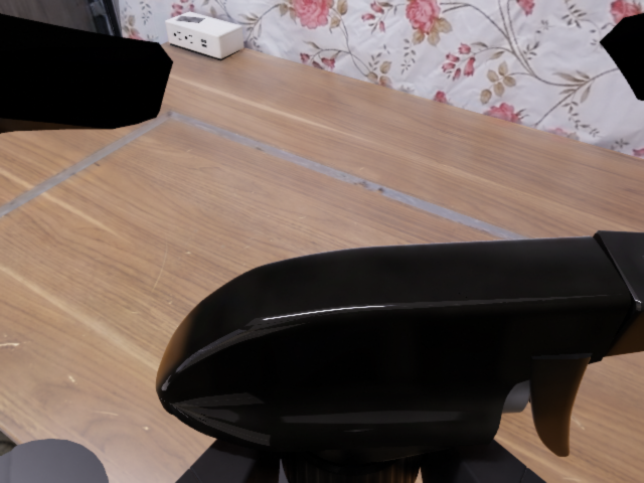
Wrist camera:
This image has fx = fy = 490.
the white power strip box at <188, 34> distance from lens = 94.8 cm
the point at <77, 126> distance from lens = 1.6 cm
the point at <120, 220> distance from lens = 60.6 cm
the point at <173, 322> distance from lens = 49.6 cm
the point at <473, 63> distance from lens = 78.3 cm
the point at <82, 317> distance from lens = 49.9 cm
